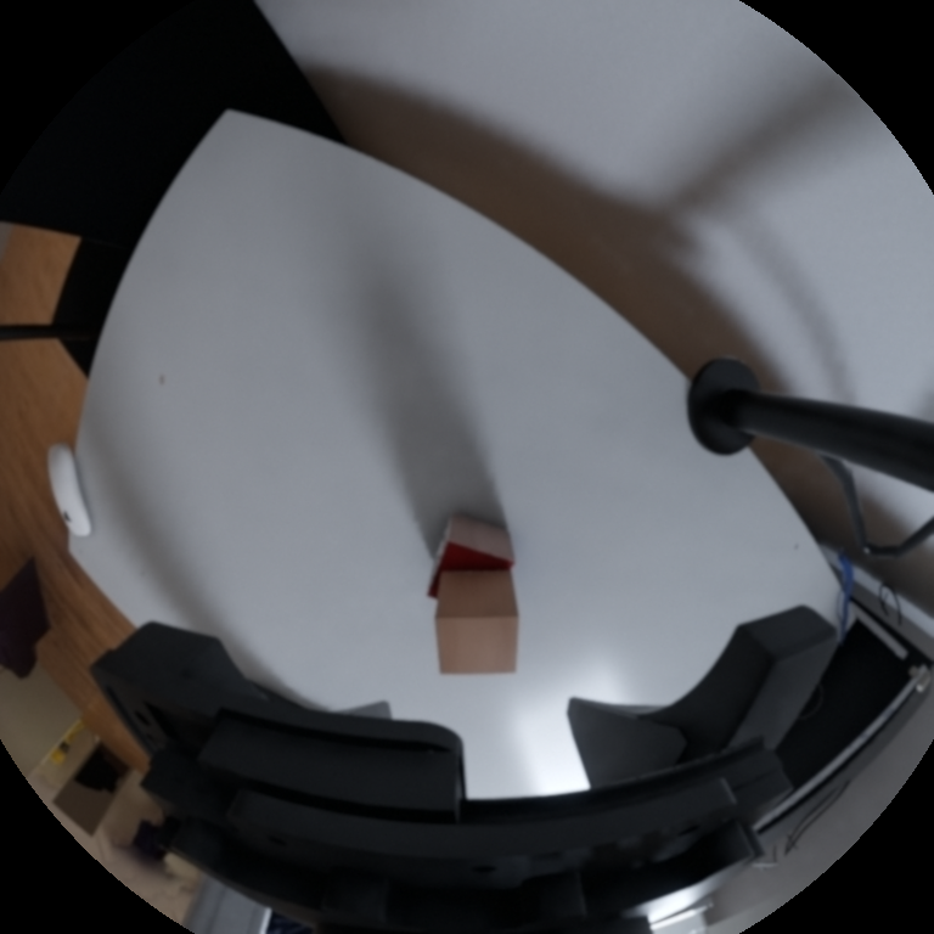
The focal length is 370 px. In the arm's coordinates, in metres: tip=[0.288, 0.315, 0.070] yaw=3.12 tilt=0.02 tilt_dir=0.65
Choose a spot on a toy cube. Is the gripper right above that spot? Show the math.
Toy cube: at (477, 538)
Going straight down, the gripper lands at: (478, 660)
Offset right in the picture ≈ -0.001 m
Offset up in the picture ≈ 0.040 m
Picture right, in the arm's axes = (cos(yaw), sin(yaw)) = (cos(3.12), sin(3.12)) = (-1.000, 0.022)
Picture up, in the arm's axes = (-sin(yaw), cos(yaw)) = (-0.022, -1.000)
Move = offset right × picture right + offset up × picture up = -0.001 × (-1.000, 0.022) + 0.040 × (-0.022, -1.000) = (0.000, -0.040) m
Target = tip + move = (0.288, 0.315) + (0.000, -0.040) = (0.288, 0.275) m
Length of the move = √(0.000² + (-0.040)²) = 0.040 m
Lined up (within 0.02 m)? 0.040 ≥ 0.02, so no
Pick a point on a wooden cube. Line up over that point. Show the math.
Wooden cube: at (467, 623)
Going straight down, the gripper lands at: (478, 660)
Offset right in the picture ≈ -0.006 m
Offset up in the picture ≈ 0.024 m
Picture right, in the arm's axes = (cos(yaw), sin(yaw)) = (cos(3.12), sin(3.12)) = (-1.000, 0.022)
Picture up, in the arm's axes = (-sin(yaw), cos(yaw)) = (-0.022, -1.000)
Move = offset right × picture right + offset up × picture up = -0.006 × (-1.000, 0.022) + 0.024 × (-0.022, -1.000) = (0.005, -0.024) m
Target = tip + move = (0.288, 0.315) + (0.005, -0.024) = (0.293, 0.291) m
Length of the move = √(0.005² + (-0.024)²) = 0.025 m
Lined up before the move (within 0.02 m)? 0.025 ≥ 0.02, so no
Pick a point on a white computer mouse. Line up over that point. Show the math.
White computer mouse: at (76, 508)
Going straight down, the gripper lands at: (478, 660)
Offset right in the picture ≈ -0.422 m
Offset up in the picture ≈ 0.043 m
Picture right, in the arm's axes = (cos(yaw), sin(yaw)) = (cos(3.12), sin(3.12)) = (-1.000, 0.022)
Picture up, in the arm's axes = (-sin(yaw), cos(yaw)) = (-0.022, -1.000)
Move = offset right × picture right + offset up × picture up = -0.422 × (-1.000, 0.022) + 0.043 × (-0.022, -1.000) = (0.421, -0.052) m
Target = tip + move = (0.288, 0.315) + (0.421, -0.052) = (0.709, 0.263) m
Length of the move = √(0.421² + (-0.052)²) = 0.424 m
Lined up before the move (within 0.02 m)? 0.424 ≥ 0.02, so no
